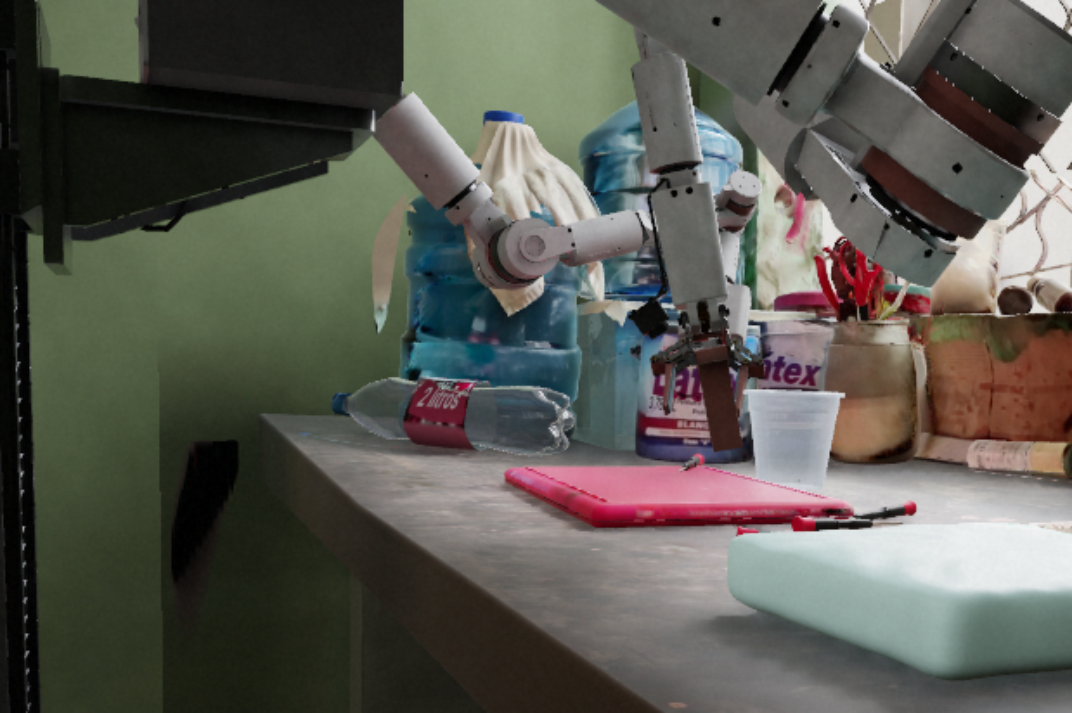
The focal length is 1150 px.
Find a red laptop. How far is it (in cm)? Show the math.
Location: (612, 497)
Opposite edges: (535, 497), (833, 497)
Size in pixels = 833 - 535 = 298 px
True size: about 28.4 cm
Distance = focal length * true size / size in pixels = 1150 * 28.4 / 298 = 109.6 cm
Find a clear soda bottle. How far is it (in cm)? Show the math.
Location: (544, 421)
Opposite edges: (344, 404), (572, 423)
Size in pixels = sqrt((572 - 344)^2 + (423 - 404)^2) = 229 px
True size: about 31.8 cm
Distance = focal length * true size / size in pixels = 1150 * 31.8 / 229 = 159.7 cm
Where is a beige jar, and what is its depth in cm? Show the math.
Location: (880, 421)
Opposite edges: (866, 322), (876, 465)
Size in pixels = sqrt((876 - 866)^2 + (465 - 322)^2) = 143 px
True size: about 19.6 cm
Distance = focal length * true size / size in pixels = 1150 * 19.6 / 143 = 157.6 cm
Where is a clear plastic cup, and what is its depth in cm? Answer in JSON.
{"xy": [787, 461], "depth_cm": 128.1}
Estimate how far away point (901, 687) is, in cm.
50.2
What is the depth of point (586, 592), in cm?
68.9
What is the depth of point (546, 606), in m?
0.647
